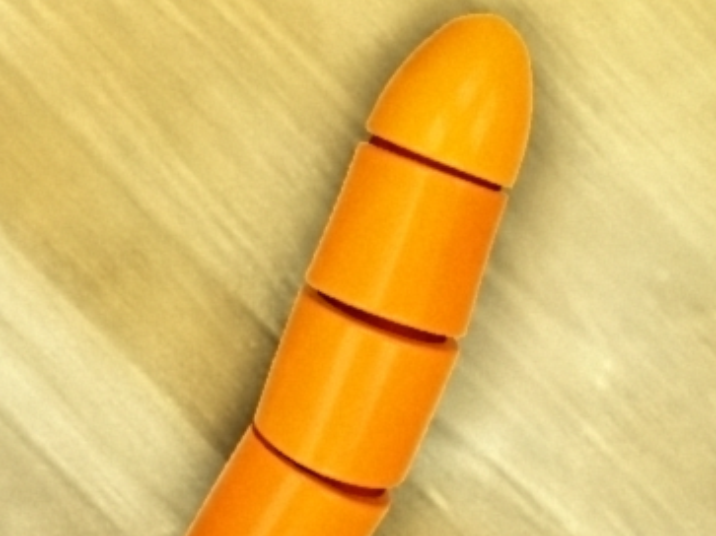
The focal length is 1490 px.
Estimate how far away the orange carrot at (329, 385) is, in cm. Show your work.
True size ≈ 3.4 cm
Edge pixels: (272, 364), (429, 422)
Apparent size = sqrt((429 - 272)^2 + (422 - 364)^2) = 167 px
Distance = focal length * true size / apparent size = 1490 * 3.4 / 167 = 30.3 cm
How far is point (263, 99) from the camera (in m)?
0.317
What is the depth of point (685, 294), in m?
0.329
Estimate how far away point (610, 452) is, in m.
0.333
